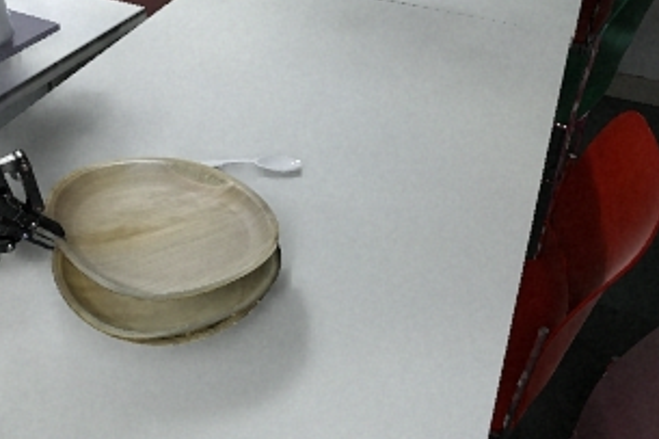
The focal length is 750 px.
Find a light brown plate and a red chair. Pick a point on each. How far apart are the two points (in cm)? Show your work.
Light brown plate: at (186, 213), depth: about 86.8 cm
Red chair: at (575, 262), depth: about 126.4 cm
Difference in the image plane: about 64.0 cm
Depth difference = 126.4 - 86.8 = 39.6 cm
Total distance = sqrt(difference in the image plane^2 + depth difference^2) = sqrt(64.0^2 + 39.6^2) = 75.3 cm
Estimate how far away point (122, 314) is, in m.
0.796
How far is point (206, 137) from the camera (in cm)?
110.0
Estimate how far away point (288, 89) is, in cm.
122.3
